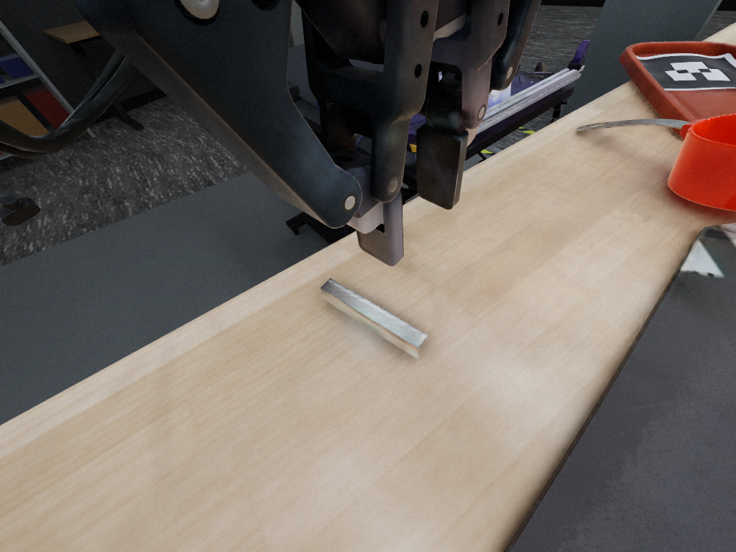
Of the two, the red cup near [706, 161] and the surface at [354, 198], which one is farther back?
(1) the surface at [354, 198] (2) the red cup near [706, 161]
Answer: 2
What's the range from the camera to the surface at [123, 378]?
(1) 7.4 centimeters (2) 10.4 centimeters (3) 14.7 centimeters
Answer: 3
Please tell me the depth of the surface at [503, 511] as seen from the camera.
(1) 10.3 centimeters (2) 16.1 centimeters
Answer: 1
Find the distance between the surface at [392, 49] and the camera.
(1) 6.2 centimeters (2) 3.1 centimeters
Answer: 1
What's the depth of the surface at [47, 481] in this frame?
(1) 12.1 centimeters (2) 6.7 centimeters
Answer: 1
